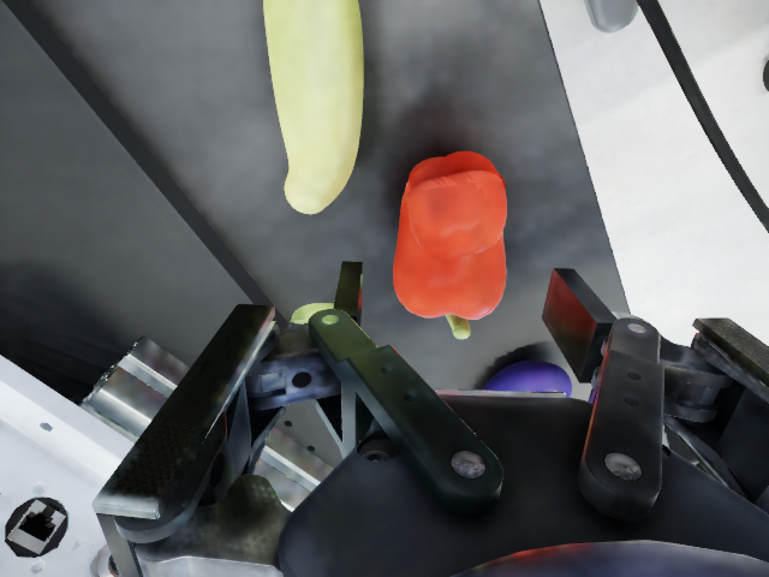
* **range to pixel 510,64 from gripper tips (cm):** 8.2
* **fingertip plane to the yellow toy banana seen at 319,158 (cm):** 0.7
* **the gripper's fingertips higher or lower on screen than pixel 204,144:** lower
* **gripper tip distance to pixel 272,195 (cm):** 9.3
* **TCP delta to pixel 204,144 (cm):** 10.3 left, 4.0 up and 4.9 forward
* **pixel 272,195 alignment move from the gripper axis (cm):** 7.6 left and 1.8 up
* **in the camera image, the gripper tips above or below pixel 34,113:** below
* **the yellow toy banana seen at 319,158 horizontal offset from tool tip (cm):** 4.8 left
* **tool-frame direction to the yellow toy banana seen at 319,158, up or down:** up
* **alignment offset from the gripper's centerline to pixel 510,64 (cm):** 2.1 right and 7.2 up
